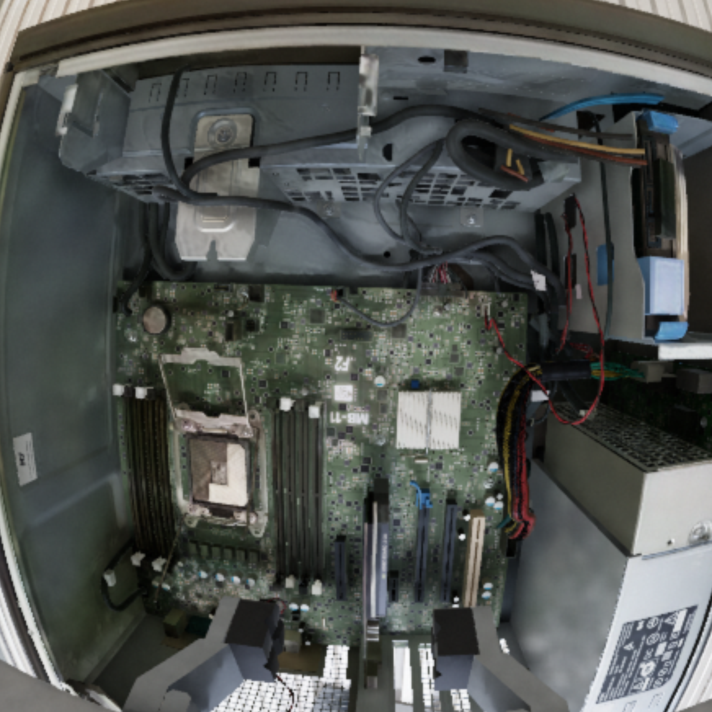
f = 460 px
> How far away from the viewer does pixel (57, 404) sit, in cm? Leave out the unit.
27.1
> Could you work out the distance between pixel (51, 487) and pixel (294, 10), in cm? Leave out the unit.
31.6
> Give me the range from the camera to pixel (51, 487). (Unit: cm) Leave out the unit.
25.7
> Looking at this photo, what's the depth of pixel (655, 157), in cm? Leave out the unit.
17.0
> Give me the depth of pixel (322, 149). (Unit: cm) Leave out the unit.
23.3
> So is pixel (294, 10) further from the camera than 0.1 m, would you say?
yes
